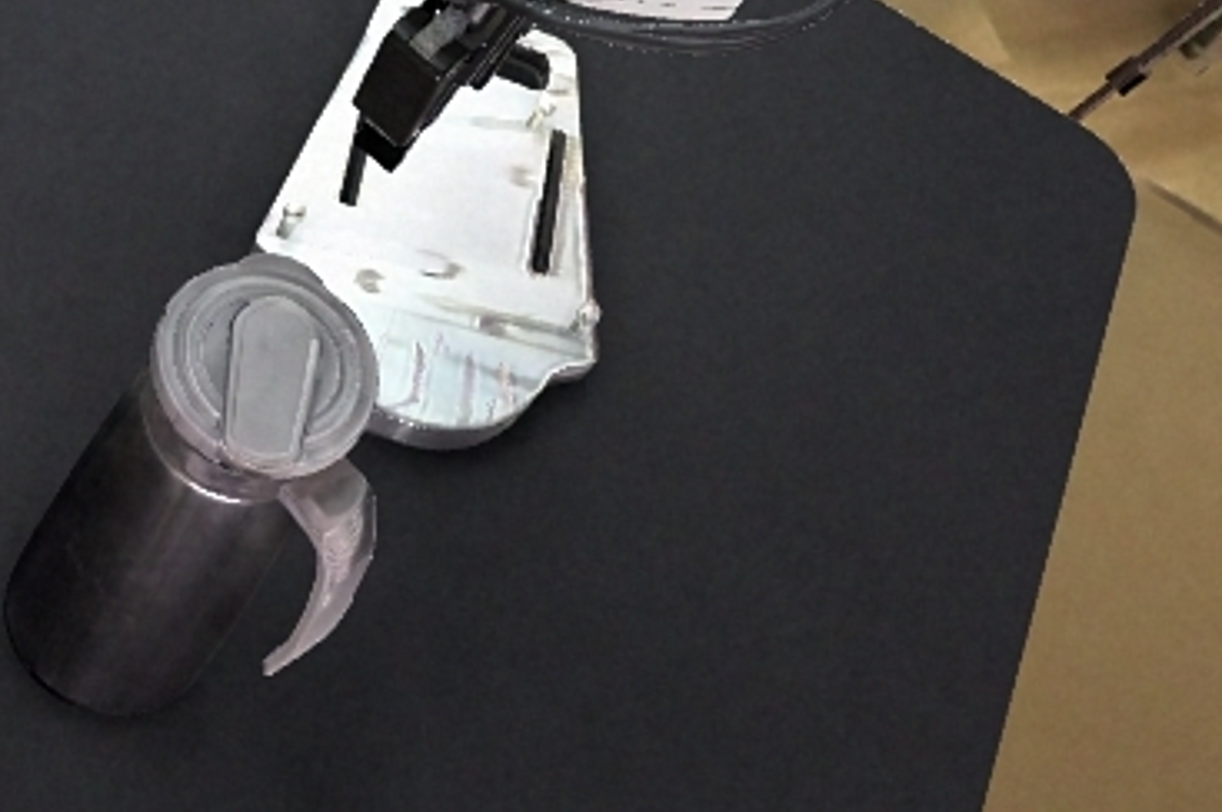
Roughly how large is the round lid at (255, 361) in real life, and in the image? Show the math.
True span: about 8.7 cm
Opposite edges: (183, 289), (346, 452)
Span in the image = sqrt((346 - 183)^2 + (452 - 289)^2) = 231 px
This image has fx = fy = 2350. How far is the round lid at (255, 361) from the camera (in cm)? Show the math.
Distance from the camera = focal length * true span / span in the image = 2350 * 8.7 / 231 = 88.5 cm
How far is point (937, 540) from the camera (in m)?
1.27
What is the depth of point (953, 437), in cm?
131.6
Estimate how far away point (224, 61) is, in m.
1.26
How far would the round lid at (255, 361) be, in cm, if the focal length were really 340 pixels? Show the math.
Distance from the camera = focal length * true span / span in the image = 340 * 8.7 / 231 = 12.8 cm
